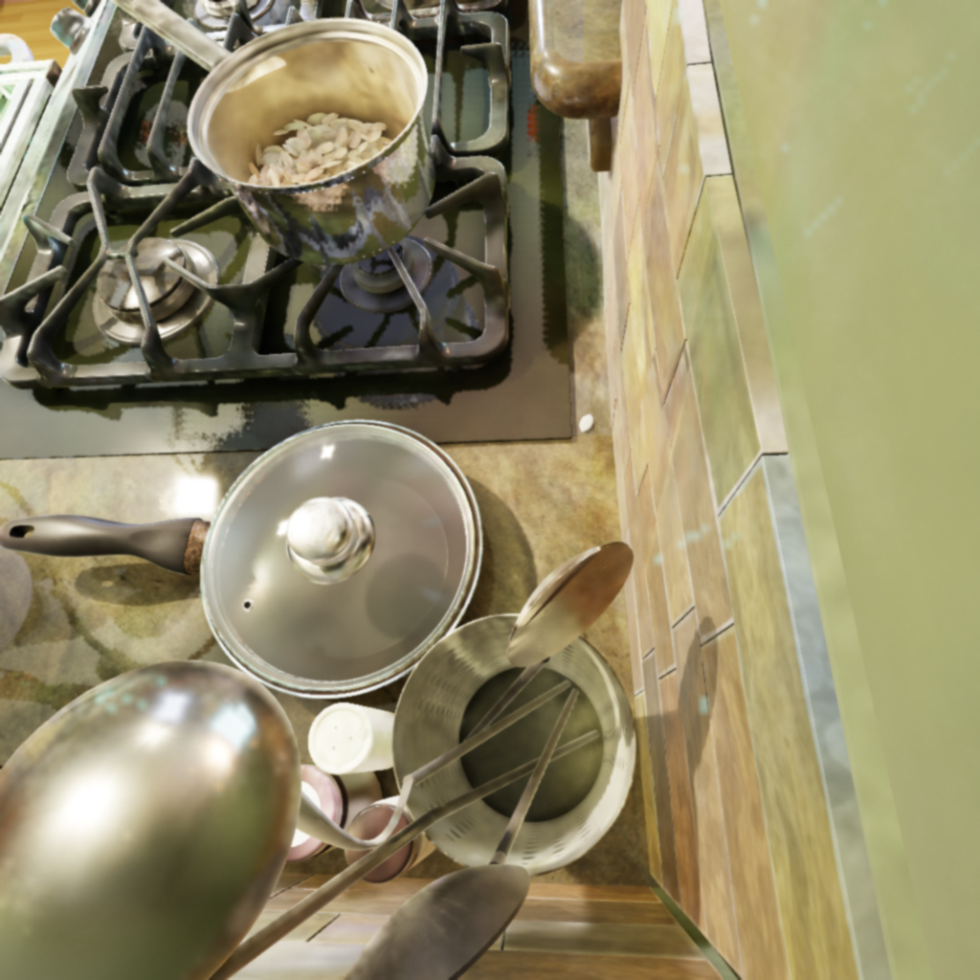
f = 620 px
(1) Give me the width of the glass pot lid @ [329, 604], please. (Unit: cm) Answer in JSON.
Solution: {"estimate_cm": 19.0}
